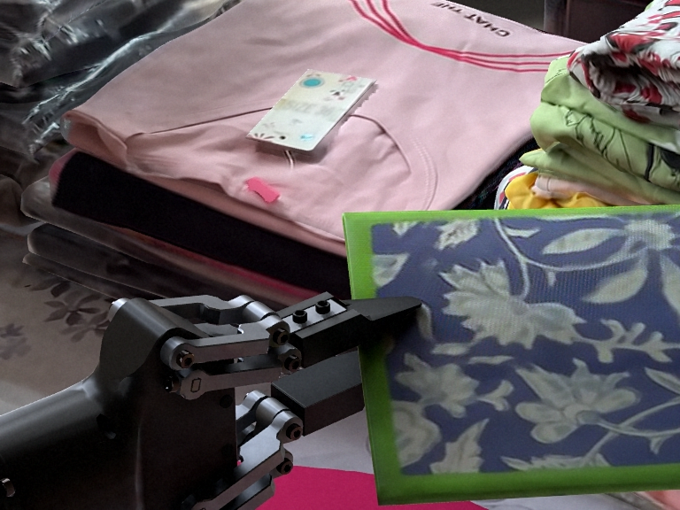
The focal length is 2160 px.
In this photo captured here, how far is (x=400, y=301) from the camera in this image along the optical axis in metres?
0.78

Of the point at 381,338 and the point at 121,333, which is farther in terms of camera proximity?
the point at 381,338

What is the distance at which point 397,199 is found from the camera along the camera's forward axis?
4.053 feet

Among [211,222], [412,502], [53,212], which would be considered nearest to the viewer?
[412,502]

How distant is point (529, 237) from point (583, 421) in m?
0.10

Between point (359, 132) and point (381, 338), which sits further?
point (359, 132)

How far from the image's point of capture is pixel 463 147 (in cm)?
125.7

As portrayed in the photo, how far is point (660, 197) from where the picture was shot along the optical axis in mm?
1052

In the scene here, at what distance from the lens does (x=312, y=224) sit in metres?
1.23

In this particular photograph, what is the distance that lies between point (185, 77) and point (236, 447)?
0.66 m

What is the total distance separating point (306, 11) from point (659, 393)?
70.7 centimetres

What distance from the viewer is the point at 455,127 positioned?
1284 mm

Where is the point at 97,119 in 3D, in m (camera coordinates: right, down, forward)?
(-0.146, -0.082, 1.307)

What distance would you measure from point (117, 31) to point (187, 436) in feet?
2.38

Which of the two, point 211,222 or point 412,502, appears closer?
point 412,502

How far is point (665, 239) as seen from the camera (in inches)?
32.10

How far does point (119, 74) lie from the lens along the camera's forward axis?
4.431 feet

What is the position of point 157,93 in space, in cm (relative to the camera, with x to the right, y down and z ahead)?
(-11.4, -10.1, 135.1)

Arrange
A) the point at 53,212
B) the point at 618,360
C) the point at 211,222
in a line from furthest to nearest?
the point at 53,212 → the point at 211,222 → the point at 618,360

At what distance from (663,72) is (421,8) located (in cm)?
40.4

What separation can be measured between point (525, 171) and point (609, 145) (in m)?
0.12

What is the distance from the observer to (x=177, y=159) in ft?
4.21

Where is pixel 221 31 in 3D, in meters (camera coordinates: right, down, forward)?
(-0.077, -0.145, 1.403)
